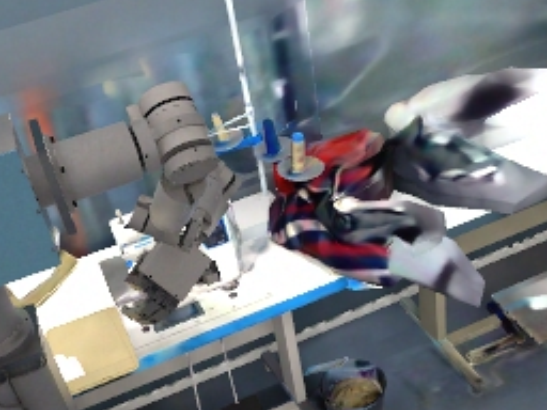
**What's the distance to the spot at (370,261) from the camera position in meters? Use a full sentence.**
Looking through the camera, the spot at (370,261) is about 1.8 m away.

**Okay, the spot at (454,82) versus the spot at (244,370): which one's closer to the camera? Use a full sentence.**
Depth-wise, of the spot at (454,82) and the spot at (244,370), the nearer is the spot at (454,82).

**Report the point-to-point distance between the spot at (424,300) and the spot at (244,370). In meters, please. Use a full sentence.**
The straight-line distance between the spot at (424,300) and the spot at (244,370) is 0.7 m.

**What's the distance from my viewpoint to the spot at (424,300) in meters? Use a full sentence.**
The spot at (424,300) lies at roughly 2.5 m from the camera.

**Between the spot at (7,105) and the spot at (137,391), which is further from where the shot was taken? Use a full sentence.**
From the camera's viewpoint, the farther of the spot at (137,391) and the spot at (7,105) is the spot at (137,391).

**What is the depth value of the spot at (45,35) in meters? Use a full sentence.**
The range from the camera to the spot at (45,35) is 1.8 m.

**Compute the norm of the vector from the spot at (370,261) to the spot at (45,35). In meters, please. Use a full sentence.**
Taking depth into account, the spot at (370,261) and the spot at (45,35) are 1.0 m apart.

